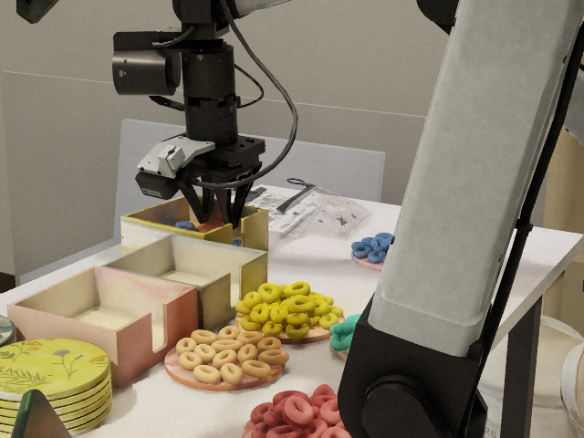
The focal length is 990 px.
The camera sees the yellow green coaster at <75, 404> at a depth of 70.8 centimetres.
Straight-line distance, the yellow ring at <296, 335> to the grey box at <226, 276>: 9.0 centimetres.
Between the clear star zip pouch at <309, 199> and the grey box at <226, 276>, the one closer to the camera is the grey box.
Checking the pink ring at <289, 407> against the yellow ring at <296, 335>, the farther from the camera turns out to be the yellow ring.
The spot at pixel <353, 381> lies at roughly 48.8 centimetres from the camera.
